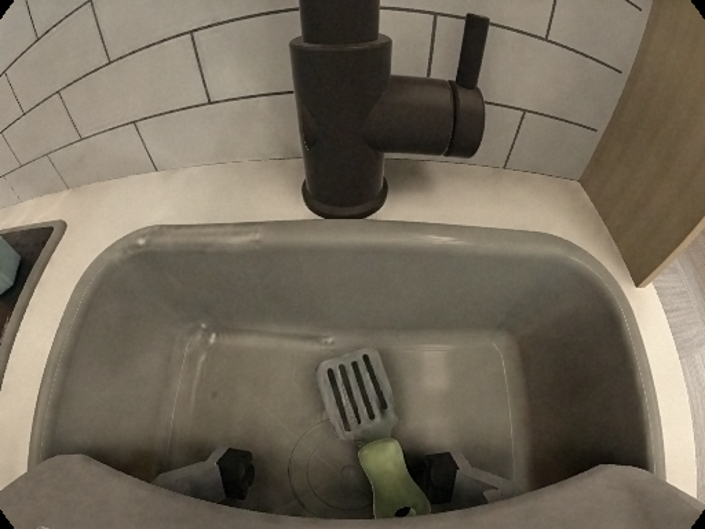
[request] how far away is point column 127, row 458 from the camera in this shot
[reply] Looks like 8.9 centimetres.
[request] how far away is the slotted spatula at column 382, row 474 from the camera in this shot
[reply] Looks like 9.9 centimetres.
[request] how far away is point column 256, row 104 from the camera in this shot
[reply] Looks like 11.6 centimetres.
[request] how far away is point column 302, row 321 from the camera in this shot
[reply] Looks like 14.4 centimetres.
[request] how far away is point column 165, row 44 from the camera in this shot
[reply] Looks like 8.5 centimetres.
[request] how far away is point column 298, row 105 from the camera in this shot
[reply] Looks like 8.4 centimetres.
